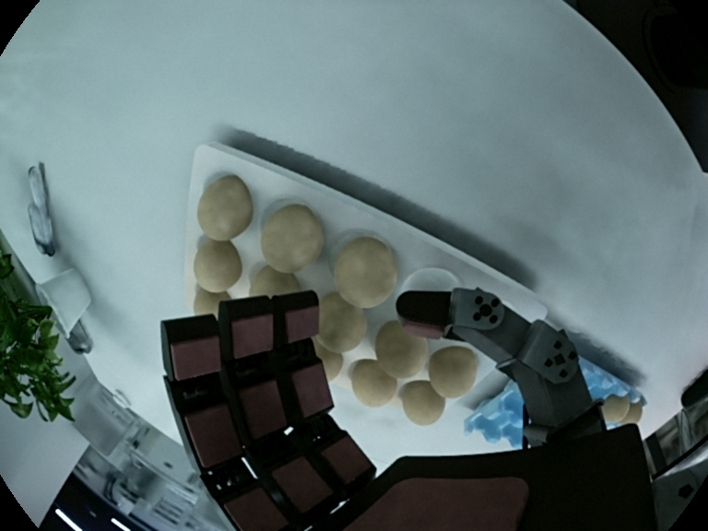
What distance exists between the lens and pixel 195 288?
238 millimetres

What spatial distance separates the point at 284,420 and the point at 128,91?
0.32m

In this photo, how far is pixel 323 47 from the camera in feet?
0.48

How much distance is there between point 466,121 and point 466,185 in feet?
0.14

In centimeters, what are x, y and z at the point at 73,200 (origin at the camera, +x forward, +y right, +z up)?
(26.7, -42.0, 9.7)

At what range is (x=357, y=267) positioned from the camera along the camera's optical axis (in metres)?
0.16

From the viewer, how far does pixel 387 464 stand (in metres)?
0.40

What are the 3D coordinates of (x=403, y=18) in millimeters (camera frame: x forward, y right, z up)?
(127, 31, 153)

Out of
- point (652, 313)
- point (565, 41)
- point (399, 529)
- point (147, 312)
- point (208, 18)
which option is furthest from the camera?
point (147, 312)

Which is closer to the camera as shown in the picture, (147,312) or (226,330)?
(226,330)

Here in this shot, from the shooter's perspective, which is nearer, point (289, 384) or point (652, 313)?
point (289, 384)

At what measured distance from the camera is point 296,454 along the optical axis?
138mm

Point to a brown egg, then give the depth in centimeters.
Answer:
(374,266), 16.4 centimeters

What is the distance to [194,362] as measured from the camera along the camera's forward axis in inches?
4.19

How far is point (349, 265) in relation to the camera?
167 millimetres

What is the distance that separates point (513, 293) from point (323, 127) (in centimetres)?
17.2

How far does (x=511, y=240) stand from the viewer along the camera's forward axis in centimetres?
18.4

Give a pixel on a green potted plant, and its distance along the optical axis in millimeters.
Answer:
(72,289), 329 millimeters

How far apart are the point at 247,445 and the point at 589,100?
1.003ft
